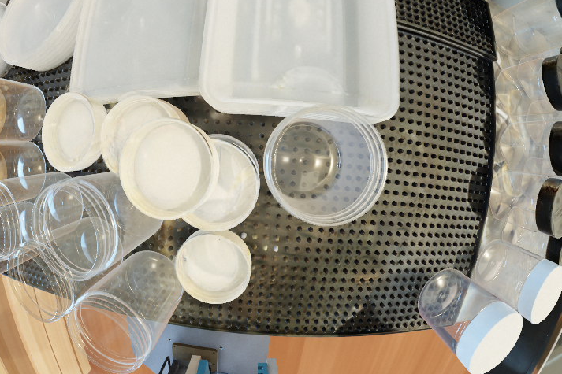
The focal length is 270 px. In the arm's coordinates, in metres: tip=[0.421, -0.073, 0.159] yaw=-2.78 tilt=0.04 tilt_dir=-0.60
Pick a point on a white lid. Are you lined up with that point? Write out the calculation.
White lid: pixel (210, 271)
Going straight down, the gripper lands at: (249, 271)
Error right in the picture ≈ -0.035 m
Error up in the picture ≈ -0.009 m
Picture right, in the arm's axes = (cos(yaw), sin(yaw)) = (cos(-2.78), sin(-2.78)) = (-0.935, -0.354)
Picture up, in the arm's axes = (-sin(yaw), cos(yaw)) = (0.354, -0.935)
Move = error right × picture right + error up × picture up = -0.035 × (-0.935, -0.354) + (-0.009) × (0.354, -0.935) = (0.030, 0.021) m
Goal = tip + move = (0.421, -0.073) + (0.030, 0.021) = (0.451, -0.052) m
Length of the move = √(0.030² + 0.021²) = 0.037 m
Lined up (within 0.02 m)? 0.037 ≥ 0.02, so no
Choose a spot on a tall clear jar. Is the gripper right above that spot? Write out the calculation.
Tall clear jar: pixel (128, 331)
Going straight down, the gripper lands at: (249, 271)
Error right in the picture ≈ -0.066 m
Error up in the picture ≈ -0.009 m
Picture right, in the arm's axes = (cos(yaw), sin(yaw)) = (cos(-2.78), sin(-2.78)) = (-0.935, -0.354)
Picture up, in the arm's axes = (-sin(yaw), cos(yaw)) = (0.354, -0.935)
Move = error right × picture right + error up × picture up = -0.066 × (-0.935, -0.354) + (-0.009) × (0.354, -0.935) = (0.059, 0.032) m
Goal = tip + move = (0.421, -0.073) + (0.059, 0.032) = (0.480, -0.041) m
Length of the move = √(0.059² + 0.032²) = 0.067 m
Lined up (within 0.02 m)? 0.067 ≥ 0.02, so no
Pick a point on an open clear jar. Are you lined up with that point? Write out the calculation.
Open clear jar: pixel (300, 156)
Going straight down, the gripper lands at: (249, 271)
Error right in the picture ≈ 0.040 m
Error up in the picture ≈ 0.088 m
Picture right, in the arm's axes = (cos(yaw), sin(yaw)) = (cos(-2.78), sin(-2.78)) = (-0.935, -0.354)
Picture up, in the arm's axes = (-sin(yaw), cos(yaw)) = (0.354, -0.935)
Move = error right × picture right + error up × picture up = 0.040 × (-0.935, -0.354) + 0.088 × (0.354, -0.935) = (-0.006, -0.096) m
Goal = tip + move = (0.421, -0.073) + (-0.006, -0.096) = (0.415, -0.169) m
Length of the move = √((-0.006)² + (-0.096)²) = 0.096 m
Lined up (within 0.02 m)? 0.096 ≥ 0.02, so no
